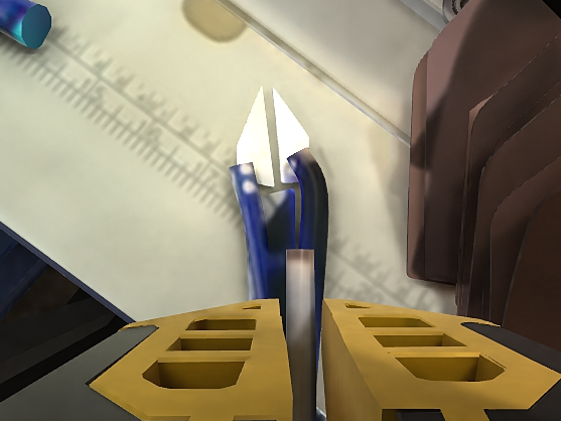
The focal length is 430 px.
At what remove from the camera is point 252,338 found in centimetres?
6.2

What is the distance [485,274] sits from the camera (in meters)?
0.136

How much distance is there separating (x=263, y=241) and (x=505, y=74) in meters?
0.090

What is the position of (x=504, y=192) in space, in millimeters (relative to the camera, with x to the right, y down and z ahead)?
(66, -5, 126)

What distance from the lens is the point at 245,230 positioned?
0.148 meters

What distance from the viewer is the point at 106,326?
828mm

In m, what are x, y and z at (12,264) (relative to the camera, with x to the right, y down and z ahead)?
(-0.386, 0.078, 0.613)

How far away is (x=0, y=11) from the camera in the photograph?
140 millimetres

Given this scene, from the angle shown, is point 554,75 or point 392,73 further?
point 392,73

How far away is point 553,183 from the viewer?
0.121 meters

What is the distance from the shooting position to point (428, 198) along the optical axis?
0.142 meters

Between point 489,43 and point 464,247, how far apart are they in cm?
6.4

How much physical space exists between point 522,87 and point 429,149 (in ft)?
0.100

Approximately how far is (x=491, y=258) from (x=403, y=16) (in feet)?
0.312

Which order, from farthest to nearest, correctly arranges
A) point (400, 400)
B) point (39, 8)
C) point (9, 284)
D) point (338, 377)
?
point (9, 284), point (39, 8), point (338, 377), point (400, 400)

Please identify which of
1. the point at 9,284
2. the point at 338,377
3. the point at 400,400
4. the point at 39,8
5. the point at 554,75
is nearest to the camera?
the point at 400,400

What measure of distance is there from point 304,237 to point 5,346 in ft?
1.354

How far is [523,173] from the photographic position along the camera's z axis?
12.3cm

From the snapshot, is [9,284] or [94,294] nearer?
[94,294]

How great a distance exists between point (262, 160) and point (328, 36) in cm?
5.4

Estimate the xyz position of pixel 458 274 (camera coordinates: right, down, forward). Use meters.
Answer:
(0.062, 0.022, 0.150)

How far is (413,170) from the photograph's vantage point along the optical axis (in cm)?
14.2

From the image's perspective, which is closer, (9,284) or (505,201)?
(505,201)
